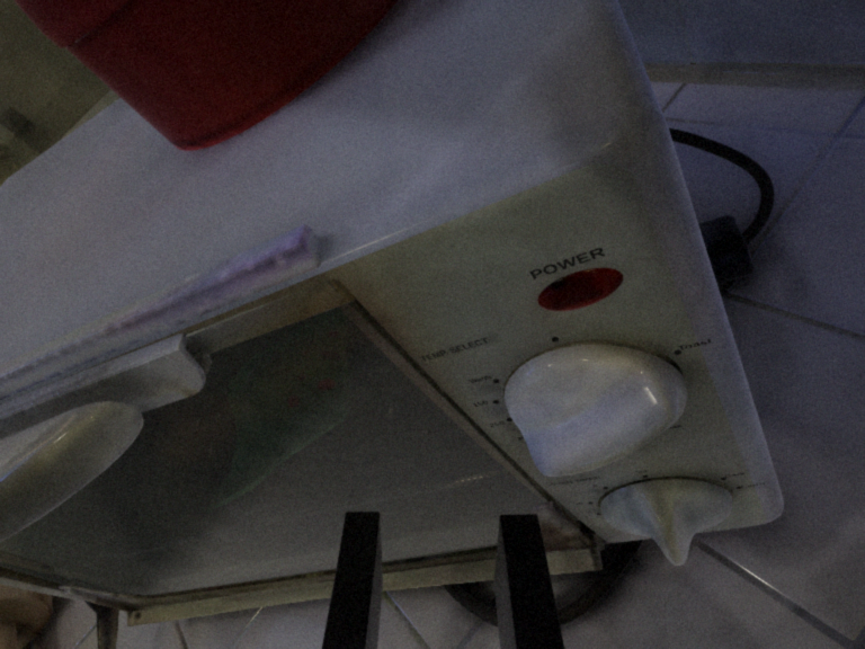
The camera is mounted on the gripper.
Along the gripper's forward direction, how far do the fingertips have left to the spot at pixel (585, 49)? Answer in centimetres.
Around 3.6 centimetres
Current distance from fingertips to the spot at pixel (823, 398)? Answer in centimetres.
Around 20.2 centimetres
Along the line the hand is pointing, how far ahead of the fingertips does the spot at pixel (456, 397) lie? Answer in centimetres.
Around 3.6 centimetres
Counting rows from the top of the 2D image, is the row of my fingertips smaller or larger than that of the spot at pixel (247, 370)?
Larger
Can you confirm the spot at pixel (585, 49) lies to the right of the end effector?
Yep
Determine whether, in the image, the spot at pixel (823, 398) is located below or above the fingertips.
Above
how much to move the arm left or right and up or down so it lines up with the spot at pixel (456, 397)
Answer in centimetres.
Right by 0.5 centimetres, up by 1.3 centimetres
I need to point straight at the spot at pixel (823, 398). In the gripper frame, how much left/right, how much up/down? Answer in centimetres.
Right by 16.1 centimetres, down by 4.5 centimetres
